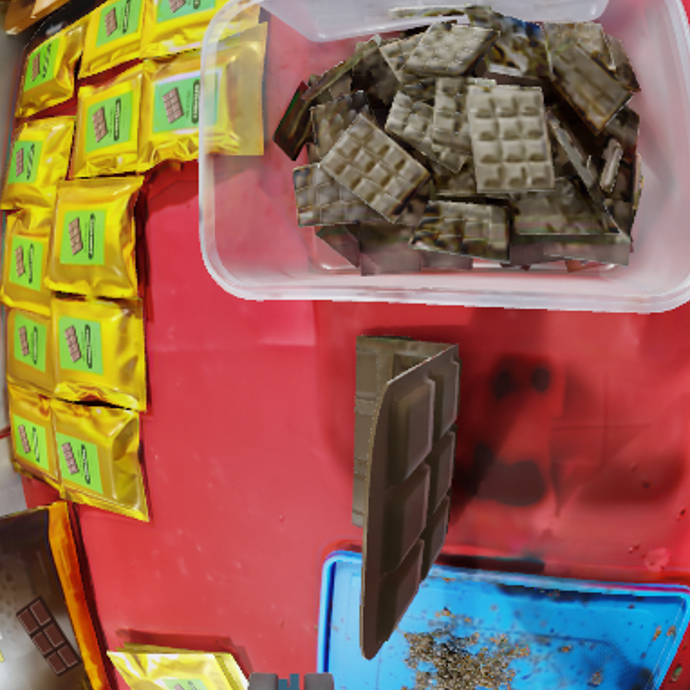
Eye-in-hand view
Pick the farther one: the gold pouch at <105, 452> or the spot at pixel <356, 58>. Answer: gold pouch at <105, 452>
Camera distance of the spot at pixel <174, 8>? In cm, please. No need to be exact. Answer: 26
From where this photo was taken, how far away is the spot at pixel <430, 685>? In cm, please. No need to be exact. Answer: 26
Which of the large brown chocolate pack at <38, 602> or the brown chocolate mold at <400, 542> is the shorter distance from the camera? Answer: brown chocolate mold
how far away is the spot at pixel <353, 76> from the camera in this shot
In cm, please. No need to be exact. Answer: 19
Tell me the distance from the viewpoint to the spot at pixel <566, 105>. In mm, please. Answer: 185
